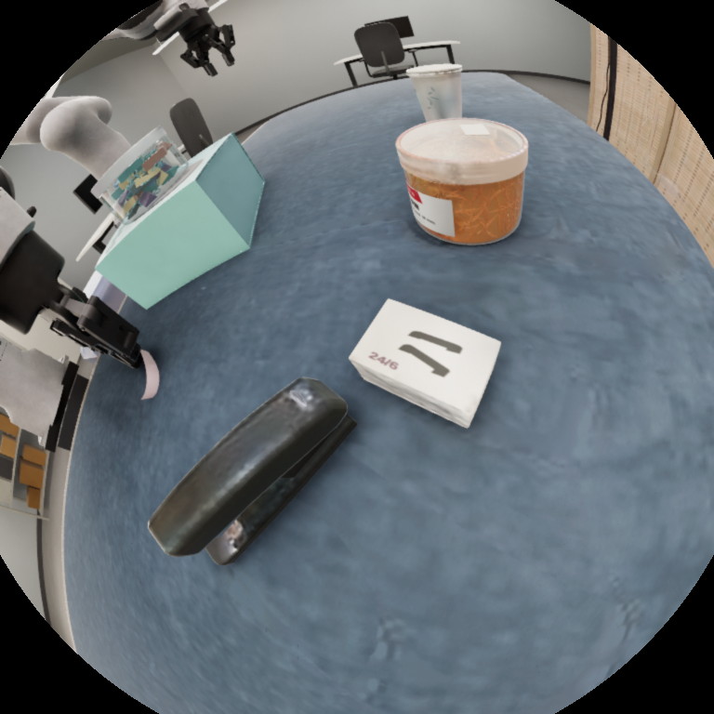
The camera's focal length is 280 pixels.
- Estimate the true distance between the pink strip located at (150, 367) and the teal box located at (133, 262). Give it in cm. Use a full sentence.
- The distance separating the pink strip located at (150, 367) and the teal box located at (133, 262) is roughly 12.2 cm.
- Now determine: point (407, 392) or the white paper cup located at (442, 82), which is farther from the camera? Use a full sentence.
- Between point (407, 392) and the white paper cup located at (442, 82), the one lying at greater depth is the white paper cup located at (442, 82).
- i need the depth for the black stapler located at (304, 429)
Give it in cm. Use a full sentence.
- Judging by eye, the black stapler located at (304, 429) is 11.0 cm from the camera.
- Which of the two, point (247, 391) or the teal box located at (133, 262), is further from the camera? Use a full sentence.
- Seen from the camera, of point (247, 391) and the teal box located at (133, 262) the further one is the teal box located at (133, 262).
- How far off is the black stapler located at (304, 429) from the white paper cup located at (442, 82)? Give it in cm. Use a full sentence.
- The distance of the white paper cup located at (442, 82) from the black stapler located at (304, 429) is about 39.3 cm.
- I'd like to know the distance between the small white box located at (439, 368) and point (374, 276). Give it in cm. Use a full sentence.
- The segment joining the small white box located at (439, 368) and point (374, 276) has a length of 9.5 cm.
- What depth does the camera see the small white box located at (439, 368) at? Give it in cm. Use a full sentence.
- The estimated depth of the small white box located at (439, 368) from the camera is 11.4 cm.
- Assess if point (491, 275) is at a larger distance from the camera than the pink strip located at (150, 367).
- no
